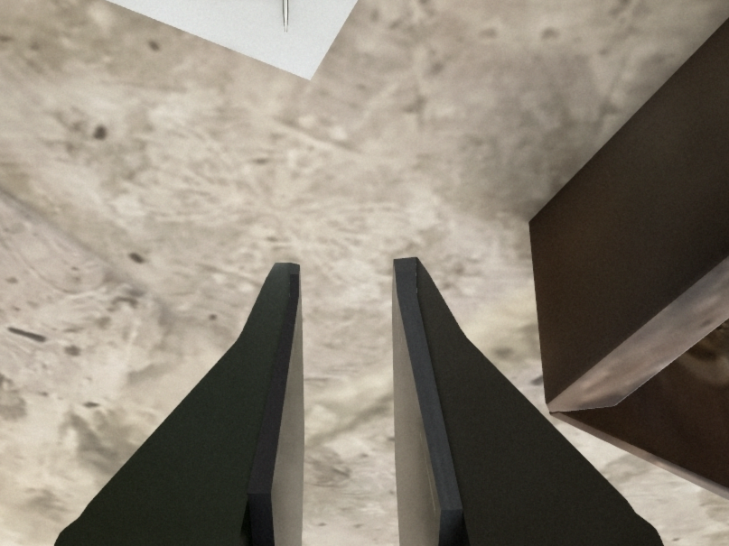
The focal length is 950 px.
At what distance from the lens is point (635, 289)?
331mm

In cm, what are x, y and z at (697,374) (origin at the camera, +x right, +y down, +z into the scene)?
(14.6, 4.5, 42.0)

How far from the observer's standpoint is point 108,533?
11.0cm

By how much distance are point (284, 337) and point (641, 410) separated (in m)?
0.271

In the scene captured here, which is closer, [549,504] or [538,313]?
[549,504]

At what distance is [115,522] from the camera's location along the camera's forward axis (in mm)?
112

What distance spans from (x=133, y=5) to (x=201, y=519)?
27.6cm

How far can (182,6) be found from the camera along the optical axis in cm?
34.6

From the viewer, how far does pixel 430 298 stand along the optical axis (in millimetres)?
158

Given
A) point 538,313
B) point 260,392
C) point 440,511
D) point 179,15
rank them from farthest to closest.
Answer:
point 538,313 → point 179,15 → point 260,392 → point 440,511

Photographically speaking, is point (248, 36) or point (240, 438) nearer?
point (240, 438)

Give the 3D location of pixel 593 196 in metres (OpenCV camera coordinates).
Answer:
(0.091, -0.030, 0.379)

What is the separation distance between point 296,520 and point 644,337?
20.0 cm

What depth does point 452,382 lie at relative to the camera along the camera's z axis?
13.7 centimetres

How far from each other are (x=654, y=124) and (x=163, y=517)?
11.51 inches

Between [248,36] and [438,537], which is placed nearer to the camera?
[438,537]

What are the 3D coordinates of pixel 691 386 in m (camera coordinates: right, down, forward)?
(0.140, 0.049, 0.412)

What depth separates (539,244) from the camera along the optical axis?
40.3cm

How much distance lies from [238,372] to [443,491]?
0.038 metres

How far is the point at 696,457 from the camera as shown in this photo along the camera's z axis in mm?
385

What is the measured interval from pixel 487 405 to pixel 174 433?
4.3 cm

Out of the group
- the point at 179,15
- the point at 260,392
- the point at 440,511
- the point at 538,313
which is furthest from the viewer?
the point at 538,313

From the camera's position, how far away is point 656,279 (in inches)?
12.69
